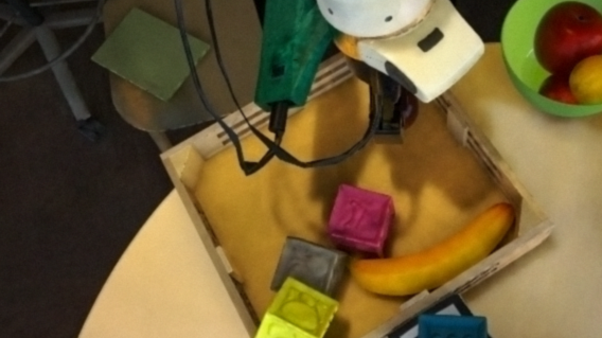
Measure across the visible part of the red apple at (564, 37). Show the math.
Physical size ≈ 7.9 cm
Edge pixels: (535, 56), (601, 15)
Size in pixels = √((601 - 535)² + (56 - 15)²) = 78 px
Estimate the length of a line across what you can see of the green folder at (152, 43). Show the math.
Physical size ≈ 17.2 cm
Edge pixels: (131, 82), (165, 22)
Size in pixels = √((165 - 131)² + (82 - 22)²) = 69 px
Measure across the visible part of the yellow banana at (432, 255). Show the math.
Physical size ≈ 15.3 cm
Edge pixels: (356, 279), (505, 233)
Size in pixels = √((505 - 356)² + (279 - 233)²) = 156 px
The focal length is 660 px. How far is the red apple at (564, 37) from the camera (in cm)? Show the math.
Distance = focal length · physical size / size in pixels = 660 · 7.9 / 78 = 66.8 cm
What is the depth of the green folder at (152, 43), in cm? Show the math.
Distance = focal length · physical size / size in pixels = 660 · 17.2 / 69 = 164.5 cm
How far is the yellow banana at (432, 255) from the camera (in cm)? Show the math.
Distance = focal length · physical size / size in pixels = 660 · 15.3 / 156 = 64.7 cm
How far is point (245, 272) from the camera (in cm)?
69.2
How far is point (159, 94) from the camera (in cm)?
153.4
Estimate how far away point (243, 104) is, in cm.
151.1
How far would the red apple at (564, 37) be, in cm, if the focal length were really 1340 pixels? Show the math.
Distance = focal length · physical size / size in pixels = 1340 · 7.9 / 78 = 135.7 cm
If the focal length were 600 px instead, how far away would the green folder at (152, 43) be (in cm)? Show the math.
Distance = focal length · physical size / size in pixels = 600 · 17.2 / 69 = 149.6 cm
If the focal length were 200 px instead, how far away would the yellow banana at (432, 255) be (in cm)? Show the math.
Distance = focal length · physical size / size in pixels = 200 · 15.3 / 156 = 19.6 cm
